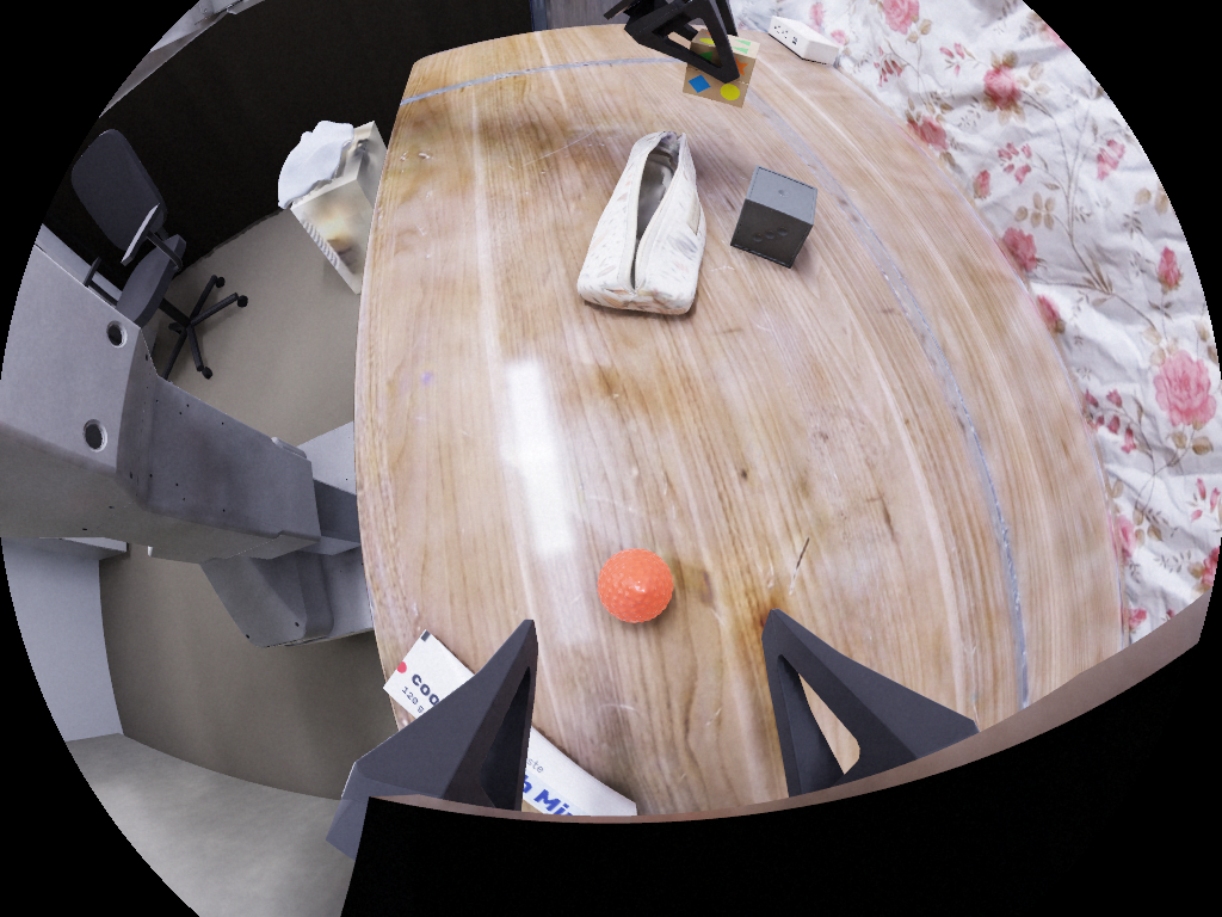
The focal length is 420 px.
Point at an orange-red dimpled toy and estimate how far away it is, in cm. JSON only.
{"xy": [633, 583], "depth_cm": 18.8}
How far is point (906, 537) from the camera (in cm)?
24.4
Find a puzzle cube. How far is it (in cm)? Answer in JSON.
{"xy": [695, 78], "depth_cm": 23.3}
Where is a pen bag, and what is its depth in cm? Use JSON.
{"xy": [668, 247], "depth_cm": 27.4}
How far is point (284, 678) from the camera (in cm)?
95.7
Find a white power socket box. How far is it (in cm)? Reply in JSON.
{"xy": [825, 53], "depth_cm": 43.0}
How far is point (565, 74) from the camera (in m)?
0.40
